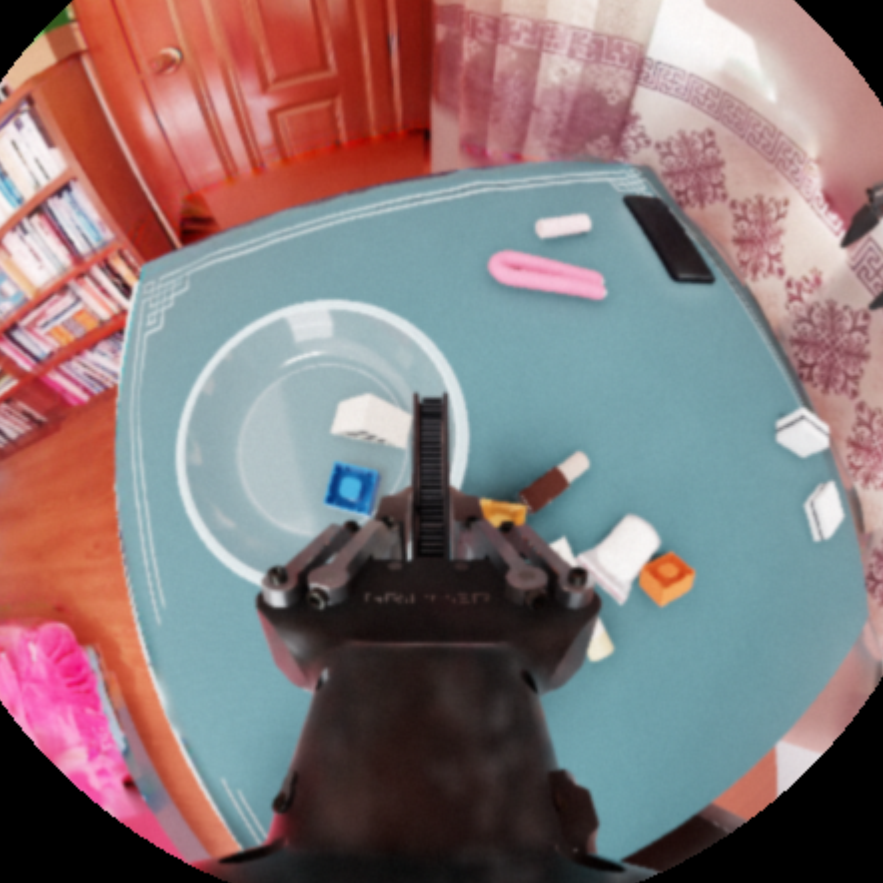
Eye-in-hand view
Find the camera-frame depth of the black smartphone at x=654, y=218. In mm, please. It's roughly 401 millimeters from the lens.
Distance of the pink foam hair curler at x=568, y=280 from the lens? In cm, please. The camera is 33.4 centimeters from the pink foam hair curler at x=568, y=280.
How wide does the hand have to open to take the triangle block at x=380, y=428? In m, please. Best guess: 0.033 meters.
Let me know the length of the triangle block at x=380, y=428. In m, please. 0.059 meters.
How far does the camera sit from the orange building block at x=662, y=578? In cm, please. Around 21.3 centimeters.
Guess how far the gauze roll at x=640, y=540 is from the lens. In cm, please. I'd estimate 21.6 centimeters.
